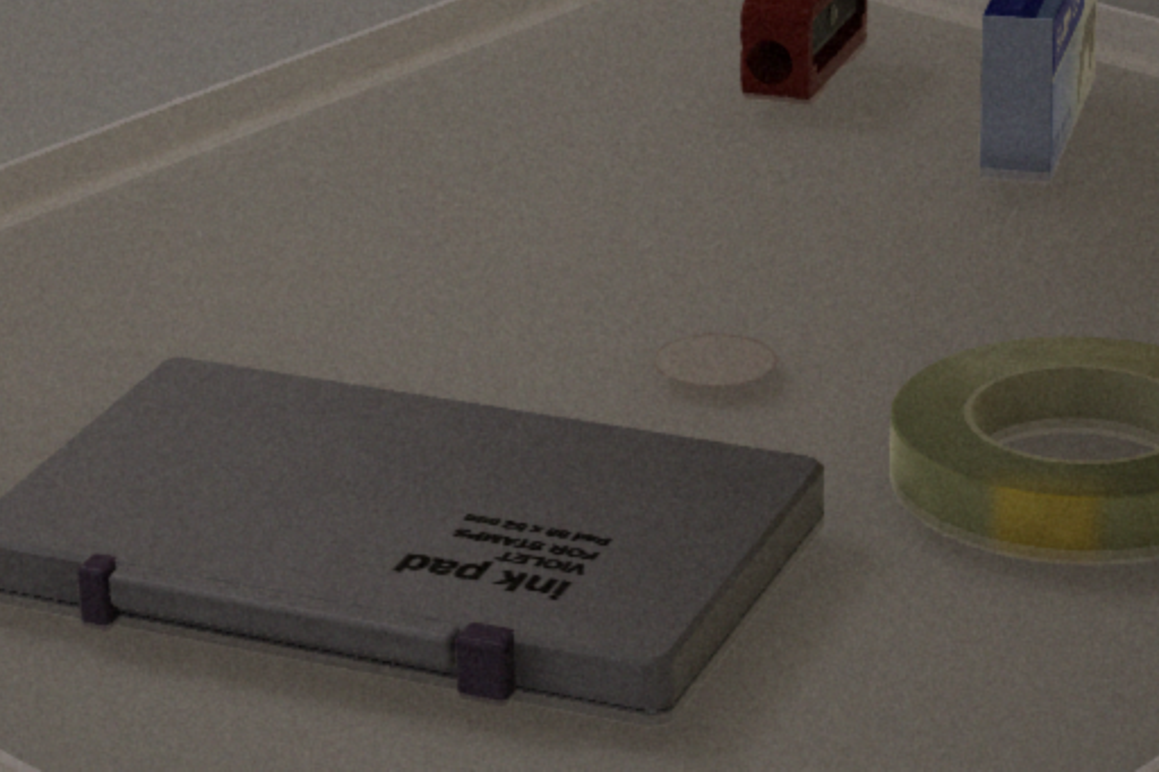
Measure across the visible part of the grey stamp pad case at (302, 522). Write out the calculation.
Physical size ~ 10.3 cm
Opposite edges: (23, 478), (762, 595)
Apparent size = sqrt((762 - 23)**2 + (595 - 478)**2) = 748 px
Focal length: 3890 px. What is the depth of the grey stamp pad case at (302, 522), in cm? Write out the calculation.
Distance from the camera = focal length * physical size / apparent size = 3890 * 10.3 / 748 = 53.6 cm
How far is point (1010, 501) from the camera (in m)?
0.516
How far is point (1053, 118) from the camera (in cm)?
63.4
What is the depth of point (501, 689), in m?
0.484
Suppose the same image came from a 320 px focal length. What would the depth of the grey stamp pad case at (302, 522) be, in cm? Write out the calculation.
Distance from the camera = focal length * physical size / apparent size = 320 * 10.3 / 748 = 4.4 cm
